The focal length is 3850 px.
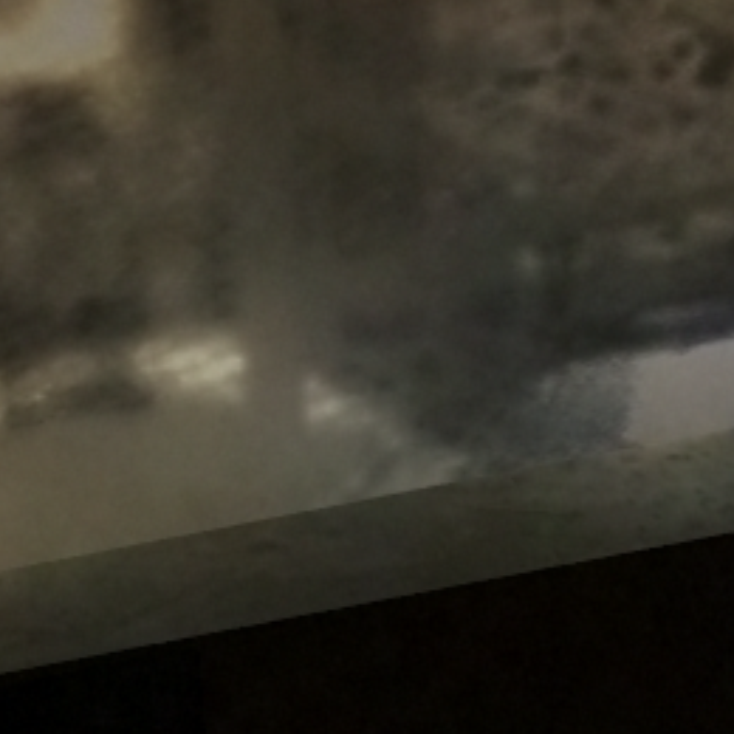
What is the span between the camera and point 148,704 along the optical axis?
2.907ft

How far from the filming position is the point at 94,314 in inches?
32.86

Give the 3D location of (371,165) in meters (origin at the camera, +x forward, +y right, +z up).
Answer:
(0.834, 0.001, 0.044)

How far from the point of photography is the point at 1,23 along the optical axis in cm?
79.0

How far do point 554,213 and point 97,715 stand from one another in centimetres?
15.7

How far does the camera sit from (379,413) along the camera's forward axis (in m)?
0.870

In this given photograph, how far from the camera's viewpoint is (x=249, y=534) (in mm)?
872

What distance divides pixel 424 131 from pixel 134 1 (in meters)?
0.075

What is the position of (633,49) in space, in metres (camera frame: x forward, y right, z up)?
(0.836, 0.058, 0.069)

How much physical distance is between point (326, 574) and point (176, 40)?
5.13 inches

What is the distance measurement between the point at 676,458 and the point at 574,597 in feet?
0.973

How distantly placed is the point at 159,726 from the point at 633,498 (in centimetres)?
12.2

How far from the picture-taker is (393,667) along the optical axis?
3.794 feet

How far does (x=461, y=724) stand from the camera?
1133 millimetres

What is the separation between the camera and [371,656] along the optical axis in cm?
116.2

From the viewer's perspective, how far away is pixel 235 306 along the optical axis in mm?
844

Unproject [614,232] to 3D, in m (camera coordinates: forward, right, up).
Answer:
(0.861, 0.055, 0.030)

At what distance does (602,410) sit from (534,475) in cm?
2.2
